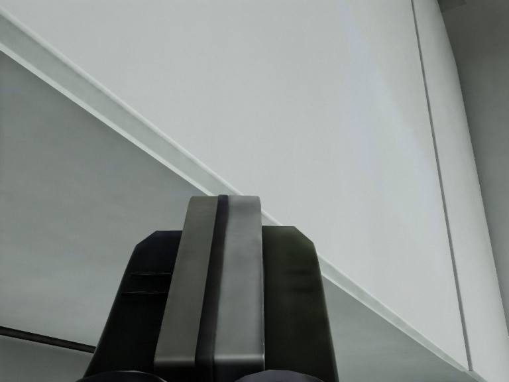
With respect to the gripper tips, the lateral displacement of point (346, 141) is 1.8 inches to the right.
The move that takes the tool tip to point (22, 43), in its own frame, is 1.2 inches to the left, 1.2 inches up and 0.5 inches forward.
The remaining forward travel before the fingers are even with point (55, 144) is 2.9 inches.
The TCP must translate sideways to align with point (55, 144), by 2.1 inches to the left.
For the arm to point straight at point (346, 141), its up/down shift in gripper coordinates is 1.5 inches down.
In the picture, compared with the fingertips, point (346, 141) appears higher.
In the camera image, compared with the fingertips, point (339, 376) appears lower.
